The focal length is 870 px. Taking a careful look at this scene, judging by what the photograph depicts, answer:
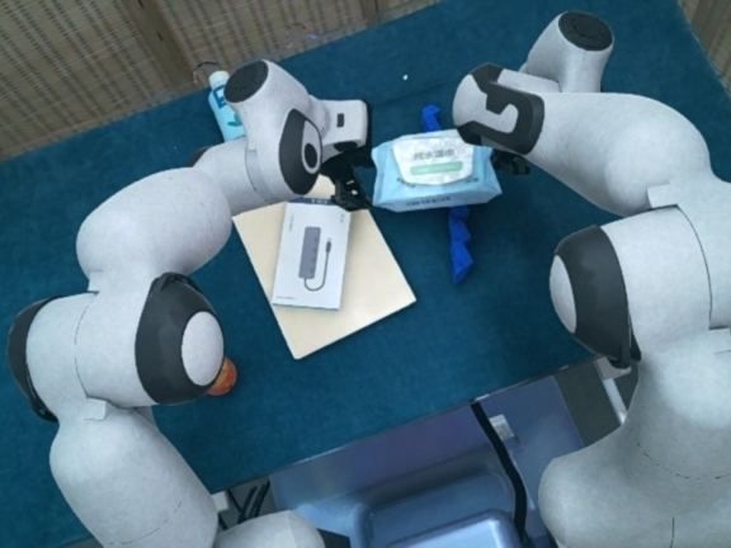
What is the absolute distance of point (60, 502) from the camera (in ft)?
4.48

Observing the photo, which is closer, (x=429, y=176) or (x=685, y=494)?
(x=685, y=494)

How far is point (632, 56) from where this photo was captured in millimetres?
1498

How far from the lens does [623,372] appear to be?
80.13 inches

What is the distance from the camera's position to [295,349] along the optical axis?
1.39 metres

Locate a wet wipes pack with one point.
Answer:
(419, 184)

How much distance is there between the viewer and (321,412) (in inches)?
53.63

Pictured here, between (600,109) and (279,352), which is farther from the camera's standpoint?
(279,352)

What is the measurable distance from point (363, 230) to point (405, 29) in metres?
0.40

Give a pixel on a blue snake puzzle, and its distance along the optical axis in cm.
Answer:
[456,227], 139.5 cm

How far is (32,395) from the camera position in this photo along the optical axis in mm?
812

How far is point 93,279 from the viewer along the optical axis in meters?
0.82

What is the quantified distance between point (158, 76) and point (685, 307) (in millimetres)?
1683

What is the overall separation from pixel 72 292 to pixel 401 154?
0.61 m

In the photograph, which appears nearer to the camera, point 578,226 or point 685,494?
point 685,494

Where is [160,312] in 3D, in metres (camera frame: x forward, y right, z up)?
(0.762, -0.181, -0.034)

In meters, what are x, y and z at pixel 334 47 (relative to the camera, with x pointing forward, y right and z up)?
(1.577, -0.057, 0.412)

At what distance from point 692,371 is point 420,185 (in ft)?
2.27

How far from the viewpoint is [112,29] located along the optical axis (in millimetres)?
1900
